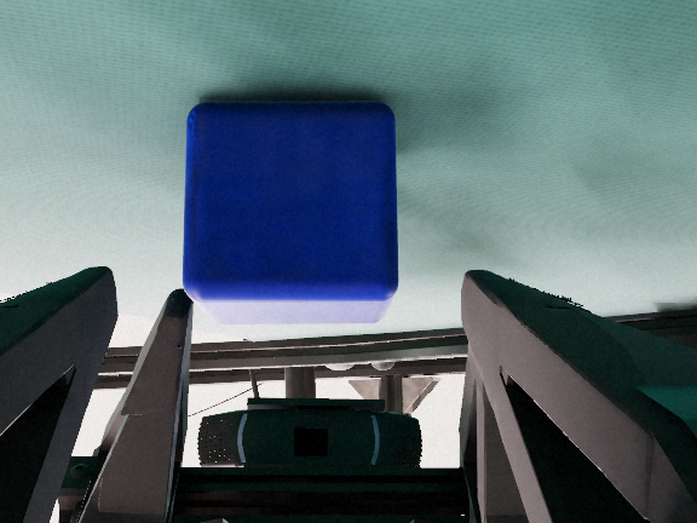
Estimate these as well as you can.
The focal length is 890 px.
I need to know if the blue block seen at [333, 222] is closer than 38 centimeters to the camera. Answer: yes
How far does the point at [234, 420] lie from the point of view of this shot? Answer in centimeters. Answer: 36 centimeters
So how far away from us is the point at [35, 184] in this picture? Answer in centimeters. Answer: 23 centimeters
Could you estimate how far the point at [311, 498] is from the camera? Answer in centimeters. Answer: 26 centimeters
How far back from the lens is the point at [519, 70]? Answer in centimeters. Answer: 16 centimeters
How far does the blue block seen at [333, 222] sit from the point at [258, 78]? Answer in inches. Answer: 1 inch
